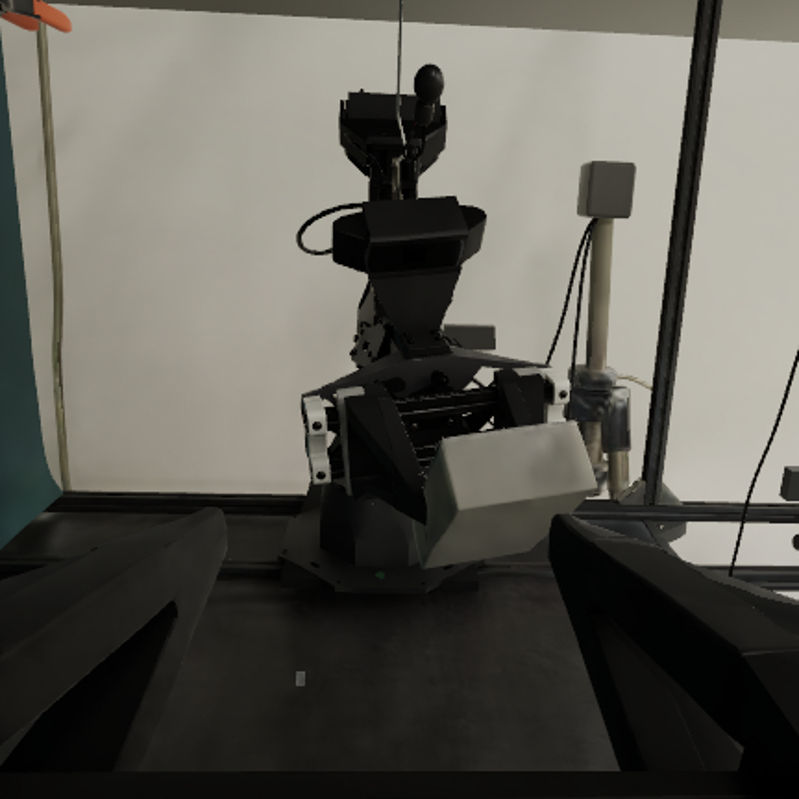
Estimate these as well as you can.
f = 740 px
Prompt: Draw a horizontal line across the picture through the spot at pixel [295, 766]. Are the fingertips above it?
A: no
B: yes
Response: B

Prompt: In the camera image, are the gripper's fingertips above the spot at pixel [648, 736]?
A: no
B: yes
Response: B

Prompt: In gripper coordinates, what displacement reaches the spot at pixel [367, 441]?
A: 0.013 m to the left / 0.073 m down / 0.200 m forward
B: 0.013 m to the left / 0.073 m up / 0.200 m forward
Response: A

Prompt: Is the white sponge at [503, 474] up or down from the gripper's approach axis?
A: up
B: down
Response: B

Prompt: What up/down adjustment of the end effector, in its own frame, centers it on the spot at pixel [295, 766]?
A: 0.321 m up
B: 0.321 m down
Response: B

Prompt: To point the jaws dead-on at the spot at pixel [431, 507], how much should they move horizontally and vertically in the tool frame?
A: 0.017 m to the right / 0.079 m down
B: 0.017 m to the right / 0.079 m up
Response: A

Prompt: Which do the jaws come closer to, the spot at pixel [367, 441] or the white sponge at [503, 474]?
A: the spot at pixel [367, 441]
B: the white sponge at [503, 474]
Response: B

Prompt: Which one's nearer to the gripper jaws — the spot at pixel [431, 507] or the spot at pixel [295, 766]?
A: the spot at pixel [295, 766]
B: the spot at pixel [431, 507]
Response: B

